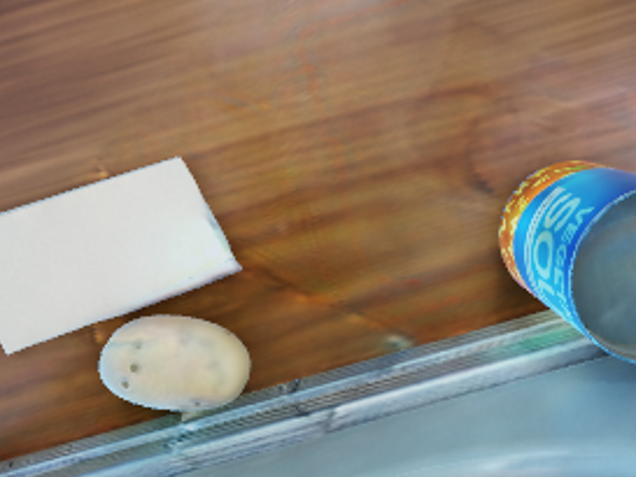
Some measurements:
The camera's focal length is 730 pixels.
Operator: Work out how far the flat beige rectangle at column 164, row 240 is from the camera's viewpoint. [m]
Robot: 0.314m
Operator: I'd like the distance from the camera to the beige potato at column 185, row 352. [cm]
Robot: 29.9cm
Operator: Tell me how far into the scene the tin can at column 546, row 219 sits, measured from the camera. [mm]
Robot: 275mm
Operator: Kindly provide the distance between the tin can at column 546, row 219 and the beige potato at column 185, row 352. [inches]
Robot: 6.0in
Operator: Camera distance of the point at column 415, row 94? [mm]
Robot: 309mm
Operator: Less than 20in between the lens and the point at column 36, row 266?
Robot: yes
